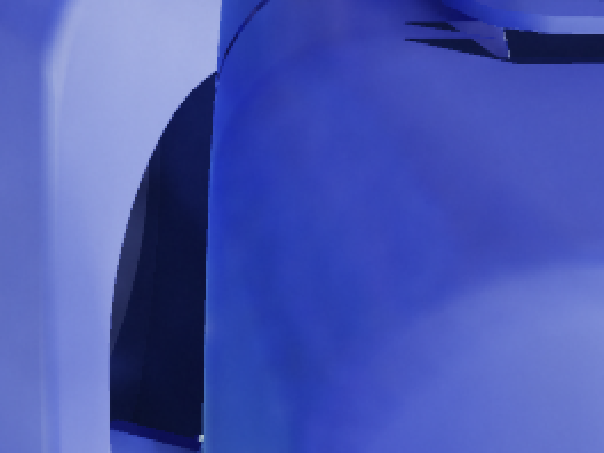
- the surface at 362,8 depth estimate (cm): 12.8
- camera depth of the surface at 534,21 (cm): 12.2
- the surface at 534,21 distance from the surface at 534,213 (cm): 1.7
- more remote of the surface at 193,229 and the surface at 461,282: surface at 193,229
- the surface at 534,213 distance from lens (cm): 11.7
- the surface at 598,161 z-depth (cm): 11.9
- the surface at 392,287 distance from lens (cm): 11.9
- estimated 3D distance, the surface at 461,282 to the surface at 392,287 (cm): 0.6
